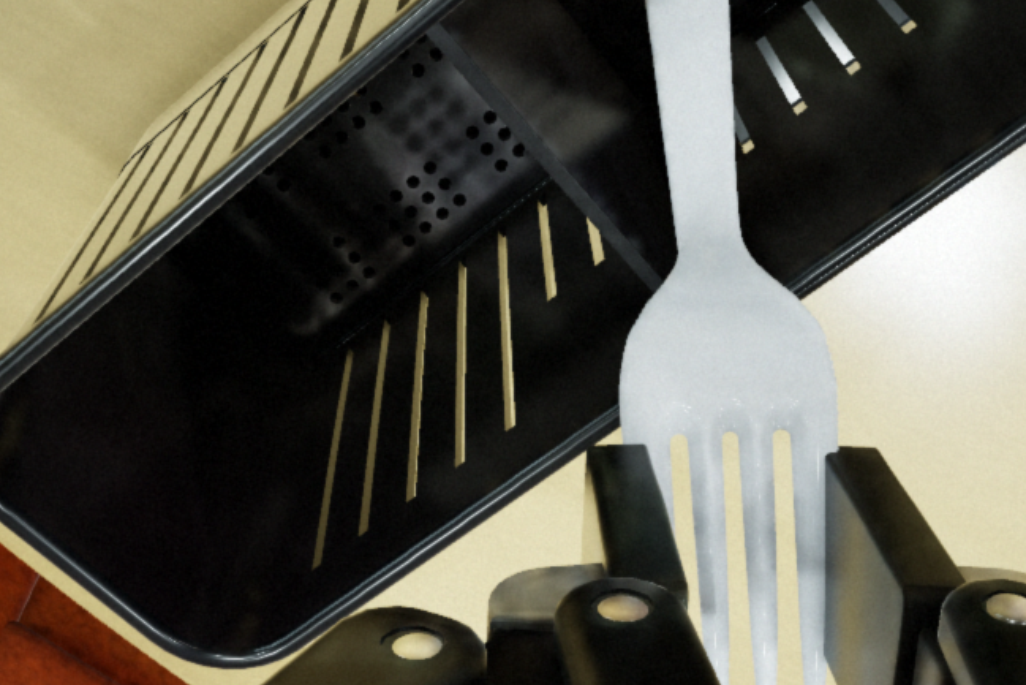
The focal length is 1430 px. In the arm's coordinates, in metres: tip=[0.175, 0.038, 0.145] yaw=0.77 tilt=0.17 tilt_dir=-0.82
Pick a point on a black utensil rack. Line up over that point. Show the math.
Black utensil rack: at (138, 431)
Where the gripper would land: (675, 324)
Offset right in the picture ≈ -0.086 m
Offset up in the picture ≈ -0.031 m
Picture right, in the arm's axes = (cos(yaw), sin(yaw)) = (cos(0.77), sin(0.77)) = (0.718, 0.696)
Picture up, in the arm's axes = (-sin(yaw), cos(yaw)) = (-0.696, 0.718)
Move = offset right × picture right + offset up × picture up = -0.086 × (0.718, 0.696) + (-0.031) × (-0.696, 0.718) = (-0.040, -0.082) m
Goal = tip + move = (0.175, 0.038) + (-0.040, -0.082) = (0.135, -0.044) m
Length of the move = √((-0.040)² + (-0.082)²) = 0.091 m
Lined up to begin with (within 0.02 m)? 0.091 ≥ 0.02, so no
